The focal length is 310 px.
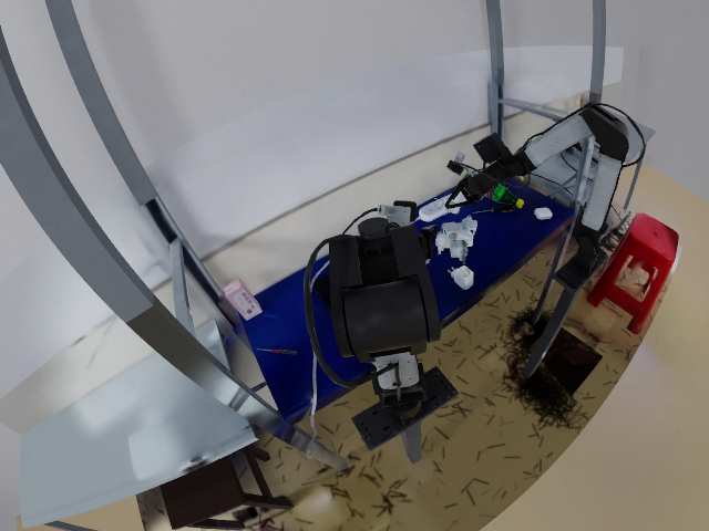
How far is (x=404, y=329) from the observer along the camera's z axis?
254 millimetres

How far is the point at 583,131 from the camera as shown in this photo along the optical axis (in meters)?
0.478

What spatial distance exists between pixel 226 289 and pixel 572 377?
1.441 meters

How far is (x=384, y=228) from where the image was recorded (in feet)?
1.726

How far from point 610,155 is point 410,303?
0.573 meters

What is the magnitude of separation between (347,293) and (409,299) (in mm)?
57

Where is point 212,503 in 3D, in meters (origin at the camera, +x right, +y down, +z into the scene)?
(-0.433, 0.726, 0.671)

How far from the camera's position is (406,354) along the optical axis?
1.001 ft

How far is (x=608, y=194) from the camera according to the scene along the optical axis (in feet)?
1.690

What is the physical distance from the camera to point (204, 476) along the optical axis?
74.0 cm

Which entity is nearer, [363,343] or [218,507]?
[363,343]

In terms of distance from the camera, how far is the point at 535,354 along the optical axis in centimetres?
104.4

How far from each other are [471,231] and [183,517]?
126.8 cm

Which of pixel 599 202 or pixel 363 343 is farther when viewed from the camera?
pixel 599 202

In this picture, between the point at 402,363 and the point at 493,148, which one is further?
the point at 493,148

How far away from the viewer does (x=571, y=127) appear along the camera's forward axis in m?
0.498

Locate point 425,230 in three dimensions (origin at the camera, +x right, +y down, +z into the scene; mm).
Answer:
(146, -71, 616)

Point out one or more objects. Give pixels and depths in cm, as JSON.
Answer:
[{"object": "red plastic stool", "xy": [641, 247], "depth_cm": 94.7}, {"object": "pink box", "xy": [248, 311], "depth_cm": 81.6}, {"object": "dark wooden stool", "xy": [204, 491], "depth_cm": 70.1}]
